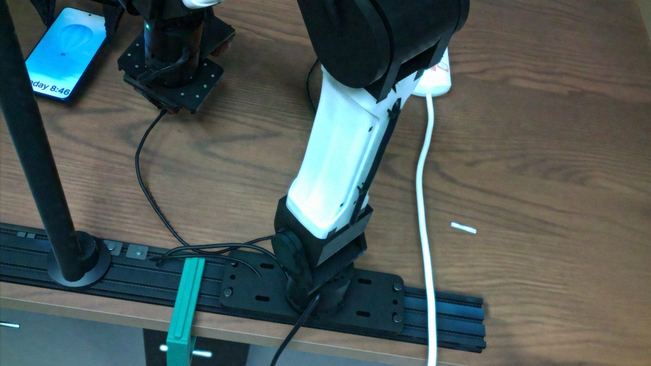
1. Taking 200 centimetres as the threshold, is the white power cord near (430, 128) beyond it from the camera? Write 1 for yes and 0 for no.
0
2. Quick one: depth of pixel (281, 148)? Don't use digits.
eighty-eight centimetres
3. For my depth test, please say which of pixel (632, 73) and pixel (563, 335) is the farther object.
pixel (632, 73)
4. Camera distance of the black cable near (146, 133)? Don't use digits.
eighty centimetres
